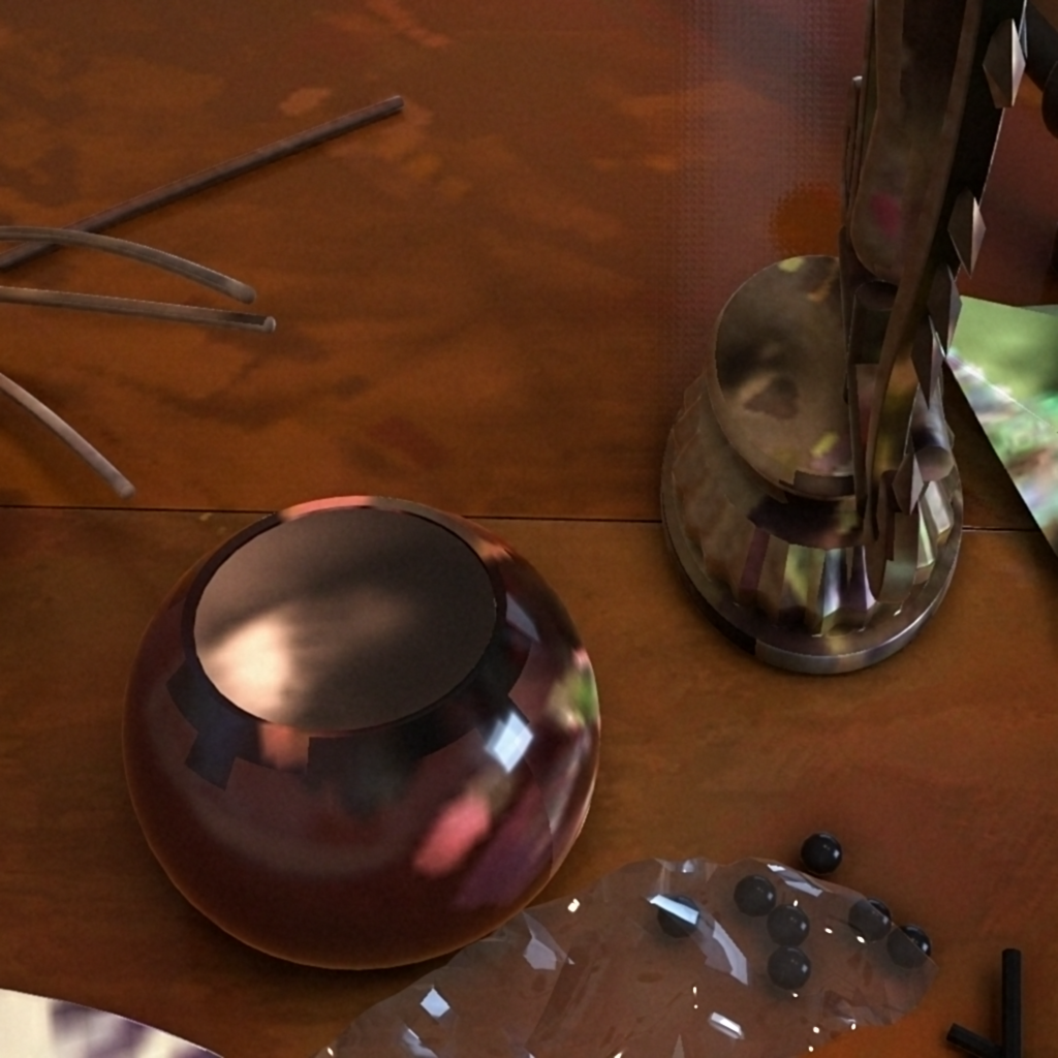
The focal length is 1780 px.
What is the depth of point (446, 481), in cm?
35.4
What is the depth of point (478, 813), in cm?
24.6
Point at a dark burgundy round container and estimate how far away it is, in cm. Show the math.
Pixel: (393, 655)
Endpoints: (121, 733), (600, 733)
Size in pixels = 600 - 121 = 479 px
True size ~ 7.0 cm
Depth = focal length * true size / size in pixels = 1780 * 7.0 / 479 = 26.0 cm
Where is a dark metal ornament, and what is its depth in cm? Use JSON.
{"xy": [832, 534], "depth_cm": 30.7}
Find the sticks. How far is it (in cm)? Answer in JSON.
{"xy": [72, 235], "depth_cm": 35.9}
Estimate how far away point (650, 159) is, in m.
0.429
